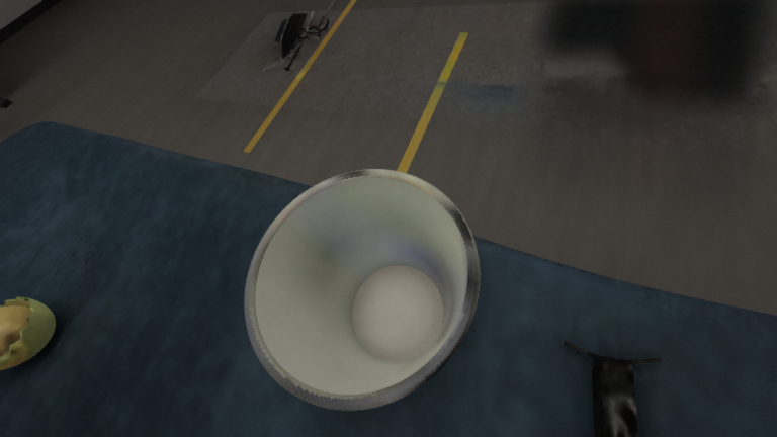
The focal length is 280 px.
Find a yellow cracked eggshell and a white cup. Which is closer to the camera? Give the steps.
Yellow cracked eggshell: at (28, 339), depth: about 18.5 cm
White cup: at (389, 259), depth: about 16.1 cm
Comparison: 16.1 < 18.5
Answer: white cup
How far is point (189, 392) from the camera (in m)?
0.165
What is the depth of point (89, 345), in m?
0.195
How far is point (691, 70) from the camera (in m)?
1.073
